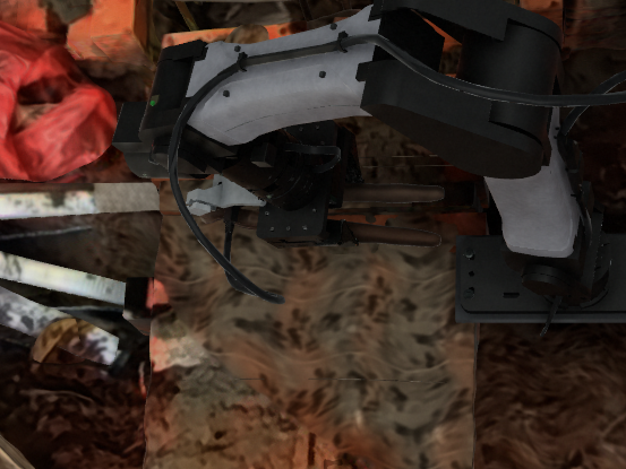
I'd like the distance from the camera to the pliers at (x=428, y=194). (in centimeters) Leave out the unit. 112.4
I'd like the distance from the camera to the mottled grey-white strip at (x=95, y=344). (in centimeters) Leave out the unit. 128.7
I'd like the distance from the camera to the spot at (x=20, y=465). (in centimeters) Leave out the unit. 116.8
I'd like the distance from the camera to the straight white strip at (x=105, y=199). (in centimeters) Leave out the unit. 134.5
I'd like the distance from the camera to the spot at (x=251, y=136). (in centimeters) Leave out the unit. 89.9
